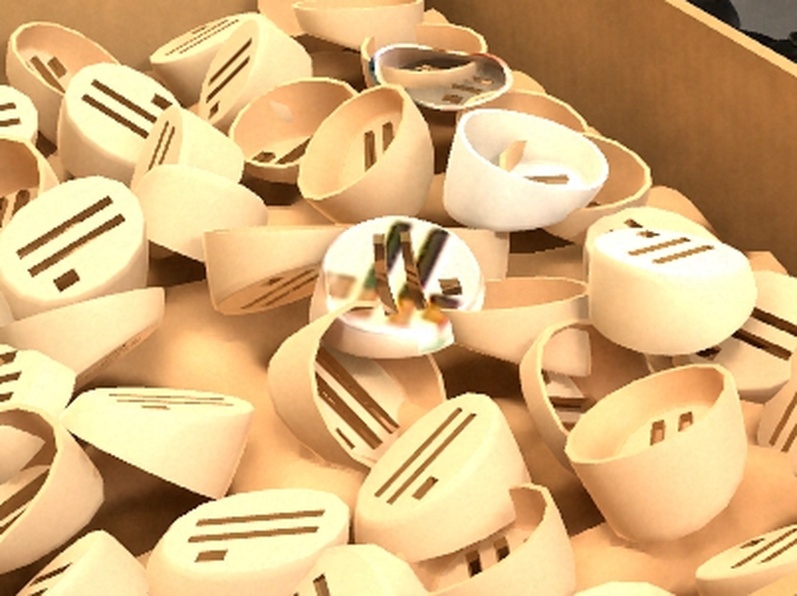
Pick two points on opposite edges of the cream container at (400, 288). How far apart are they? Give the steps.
Actual size ~ 5.7 cm
Edge pixels: (317, 278), (483, 299)
Size in the image = sqrt((483 - 317)**2 + (299 - 278)**2) = 167 px
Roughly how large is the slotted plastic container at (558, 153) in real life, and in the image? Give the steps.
Actual size ~ 5.6 cm
Edge pixels: (448, 161), (598, 191)
Size in the image = sqrt((598 - 448)**2 + (191 - 161)**2) = 153 px
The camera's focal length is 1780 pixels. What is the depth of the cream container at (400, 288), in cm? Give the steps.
Depth = focal length * actual size / size in the image = 1780 * 5.7 / 167 = 60.8 cm
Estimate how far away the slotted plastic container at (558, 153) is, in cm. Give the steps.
Depth = focal length * actual size / size in the image = 1780 * 5.6 / 153 = 65.2 cm
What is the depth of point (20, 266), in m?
0.642
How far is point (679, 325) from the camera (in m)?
0.574
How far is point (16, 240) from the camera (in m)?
0.648
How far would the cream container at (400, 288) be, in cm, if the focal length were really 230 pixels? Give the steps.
Depth = focal length * actual size / size in the image = 230 * 5.7 / 167 = 7.9 cm
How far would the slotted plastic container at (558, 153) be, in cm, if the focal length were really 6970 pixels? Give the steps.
Depth = focal length * actual size / size in the image = 6970 * 5.6 / 153 = 255.1 cm
